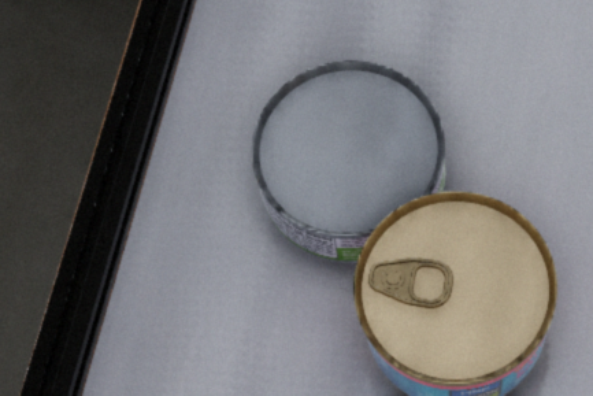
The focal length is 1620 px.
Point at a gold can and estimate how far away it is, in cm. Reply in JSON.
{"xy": [507, 374], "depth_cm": 66.3}
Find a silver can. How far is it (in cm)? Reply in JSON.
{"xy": [312, 137], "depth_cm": 71.8}
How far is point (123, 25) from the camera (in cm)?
173.5
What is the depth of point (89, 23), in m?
1.737
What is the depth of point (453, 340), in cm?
66.3
